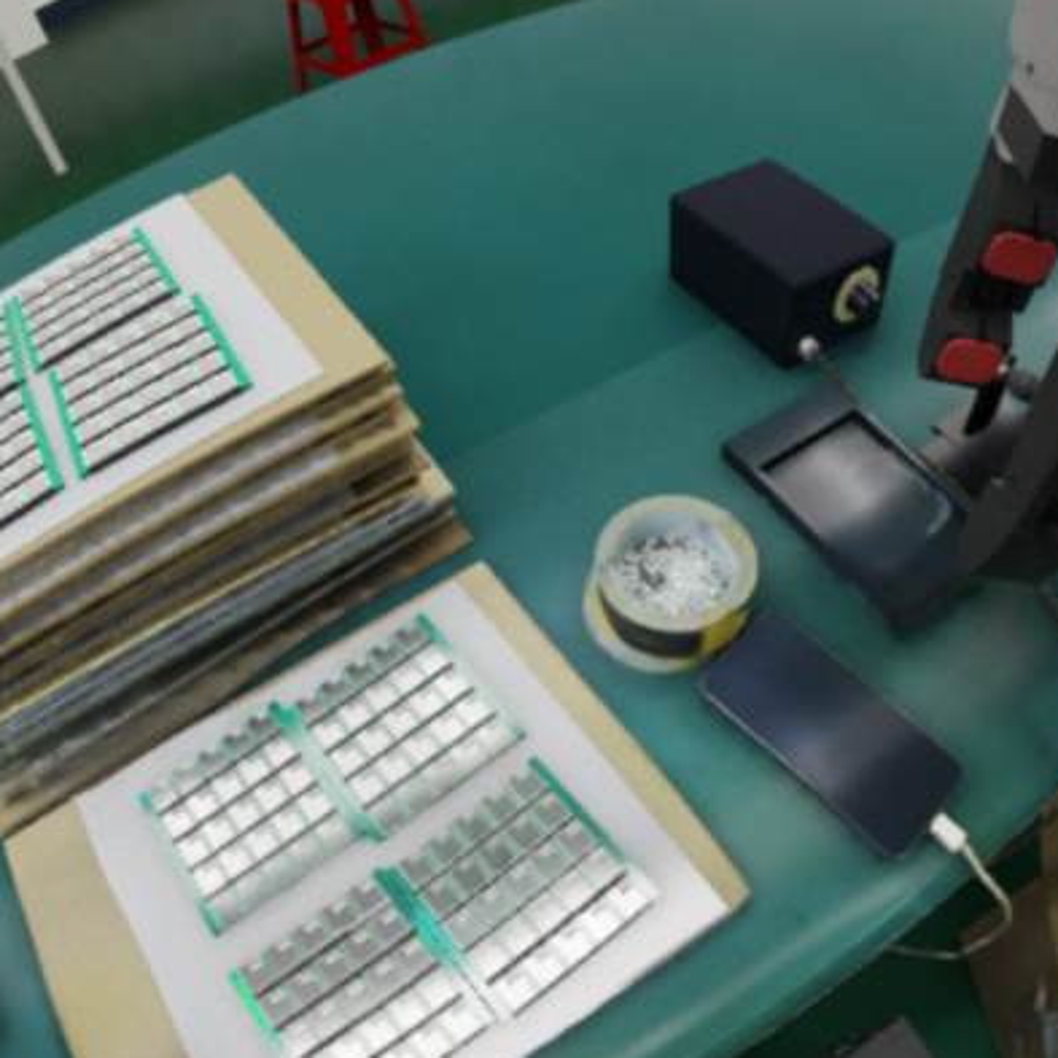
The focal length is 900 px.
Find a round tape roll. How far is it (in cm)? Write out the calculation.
Location: (687, 537)
Opposite edges: (595, 561), (748, 609)
Size in pixels = √((748 - 595)² + (609 - 561)²) = 160 px
True size ≈ 9.3 cm
Depth = focal length × true size / size in pixels = 900 × 9.3 / 160 = 52.3 cm
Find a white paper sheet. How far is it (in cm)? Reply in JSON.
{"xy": [187, 986], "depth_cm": 45.9}
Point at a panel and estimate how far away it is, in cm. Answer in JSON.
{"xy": [165, 367], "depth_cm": 46.7}
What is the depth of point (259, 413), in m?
0.441
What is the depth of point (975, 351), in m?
0.373
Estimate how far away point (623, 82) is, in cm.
85.9
